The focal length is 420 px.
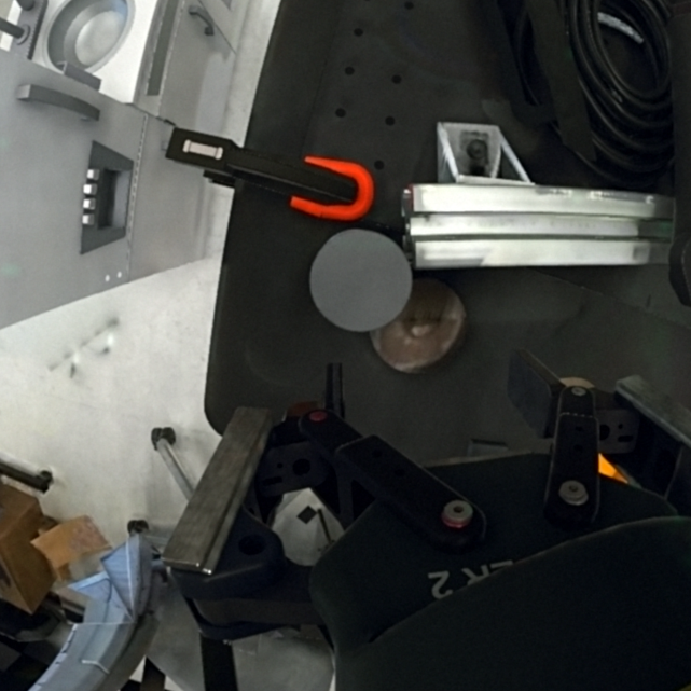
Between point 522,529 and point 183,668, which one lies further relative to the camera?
point 183,668

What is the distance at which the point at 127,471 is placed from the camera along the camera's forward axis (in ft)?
3.631

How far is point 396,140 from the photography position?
0.684 feet

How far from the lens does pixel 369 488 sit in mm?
92

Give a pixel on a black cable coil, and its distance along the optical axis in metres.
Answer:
(581, 18), 0.162 metres

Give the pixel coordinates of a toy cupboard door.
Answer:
(199,104)

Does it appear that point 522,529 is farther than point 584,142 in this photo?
No

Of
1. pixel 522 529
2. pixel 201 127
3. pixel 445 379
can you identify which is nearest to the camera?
pixel 522 529

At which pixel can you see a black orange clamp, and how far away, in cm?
[329,181], 19.3 cm

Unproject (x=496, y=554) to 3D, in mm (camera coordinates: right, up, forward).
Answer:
(29, -40, 71)

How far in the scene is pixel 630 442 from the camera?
0.379ft

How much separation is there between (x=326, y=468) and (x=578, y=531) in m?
0.073

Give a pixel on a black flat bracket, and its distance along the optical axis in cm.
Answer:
(547, 32), 14.8 cm

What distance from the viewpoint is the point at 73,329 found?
0.979m

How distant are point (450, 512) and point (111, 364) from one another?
113.3 cm

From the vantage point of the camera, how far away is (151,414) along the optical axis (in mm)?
1049

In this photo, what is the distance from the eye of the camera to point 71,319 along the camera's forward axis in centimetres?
97.2

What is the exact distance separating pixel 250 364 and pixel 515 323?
0.168 metres

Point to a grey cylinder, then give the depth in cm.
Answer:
(372, 277), 17.9 cm

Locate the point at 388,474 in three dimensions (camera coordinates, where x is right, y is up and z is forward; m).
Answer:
(0.010, -0.029, 0.090)

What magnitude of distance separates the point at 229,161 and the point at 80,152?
32.9cm

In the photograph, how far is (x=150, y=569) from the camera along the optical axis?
23.89 inches
